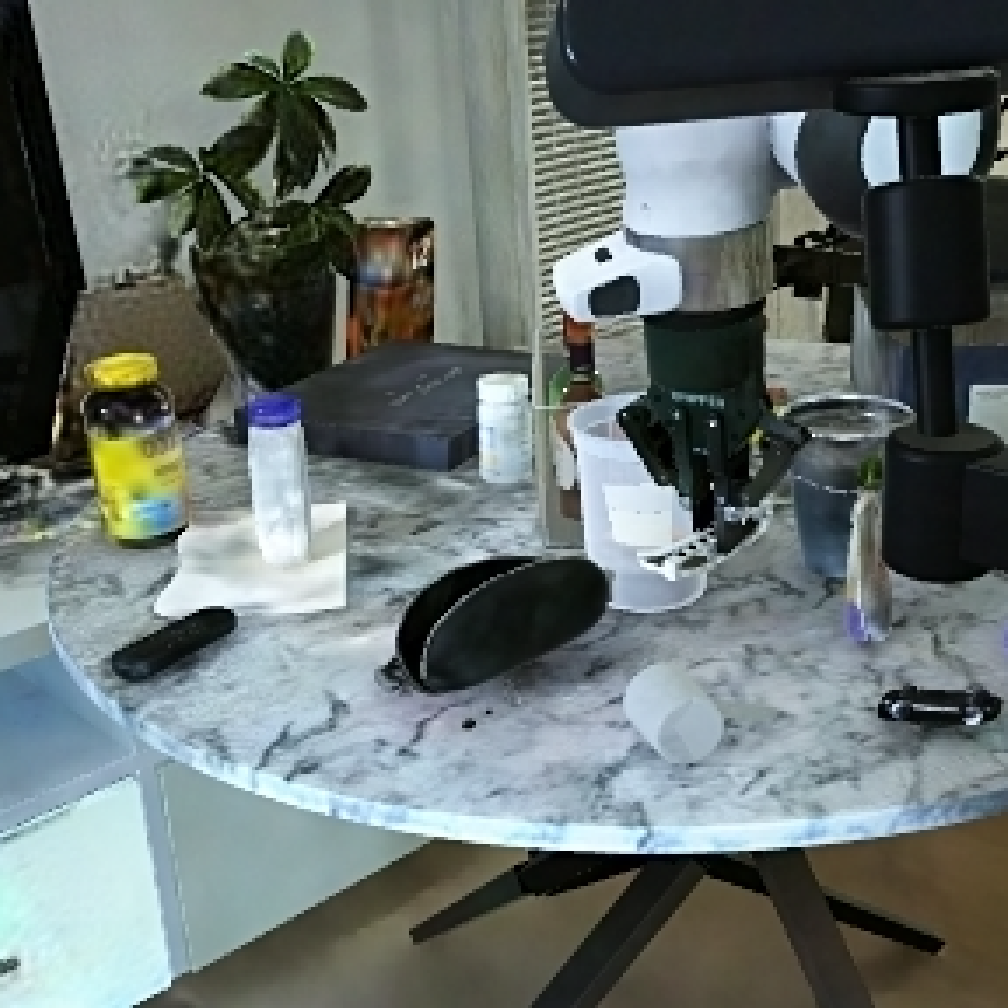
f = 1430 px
I'm about to grab the yellow capped bottle at x=141, y=519. How wide is it? 7.4 centimeters
Find which of the open black spectacle case at x=498, y=635 and the potted plant at x=264, y=257 lies farther from the camera. the potted plant
distance from camera to the yellow capped bottle at x=141, y=519? 123.2 centimeters
How long is the open black spectacle case at x=498, y=635, as best you can tell? 17.0 centimeters
